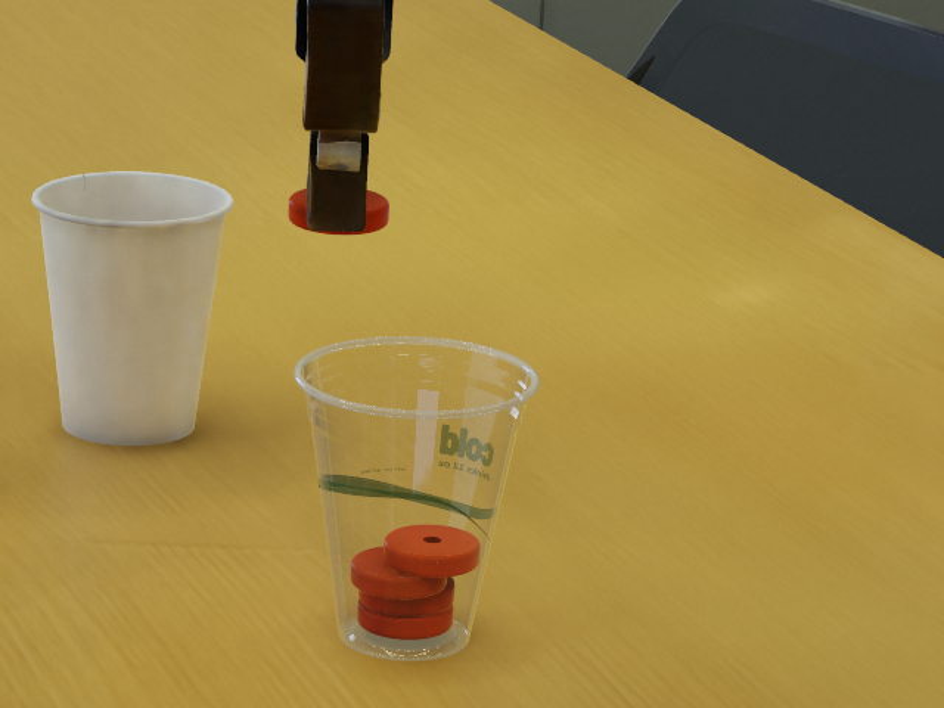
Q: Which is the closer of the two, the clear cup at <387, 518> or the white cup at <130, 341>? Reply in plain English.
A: The nearer one is the clear cup.
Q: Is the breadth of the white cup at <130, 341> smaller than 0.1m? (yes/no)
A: Yes
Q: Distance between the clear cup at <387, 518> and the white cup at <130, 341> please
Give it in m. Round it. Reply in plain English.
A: About 0.3m.
